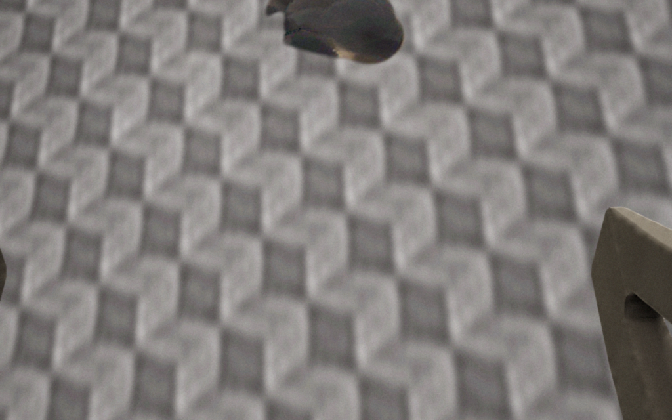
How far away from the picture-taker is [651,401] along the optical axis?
0.11 metres

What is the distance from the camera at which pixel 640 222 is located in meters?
0.11

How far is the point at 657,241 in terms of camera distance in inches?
4.09

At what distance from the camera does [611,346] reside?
0.12 meters

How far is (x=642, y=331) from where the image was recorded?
11.4 cm

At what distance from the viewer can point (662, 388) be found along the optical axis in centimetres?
10.9

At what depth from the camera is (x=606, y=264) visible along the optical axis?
12.3cm

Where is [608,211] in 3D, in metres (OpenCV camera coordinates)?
(0.043, 0.000, 0.122)

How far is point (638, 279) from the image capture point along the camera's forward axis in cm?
11.0

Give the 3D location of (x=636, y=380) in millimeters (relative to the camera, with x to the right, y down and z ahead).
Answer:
(44, 25, 112)

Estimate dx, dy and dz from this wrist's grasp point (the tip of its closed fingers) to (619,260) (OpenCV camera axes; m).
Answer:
(0.050, 0.003, -0.009)

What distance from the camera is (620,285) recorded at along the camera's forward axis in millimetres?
117

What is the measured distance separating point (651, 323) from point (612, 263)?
11 millimetres

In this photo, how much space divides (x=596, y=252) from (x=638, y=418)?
0.03 meters

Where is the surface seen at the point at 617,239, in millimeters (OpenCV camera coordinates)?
(43, 5, 118)

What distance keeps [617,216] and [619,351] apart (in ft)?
0.07

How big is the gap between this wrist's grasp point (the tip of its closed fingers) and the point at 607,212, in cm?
5.0
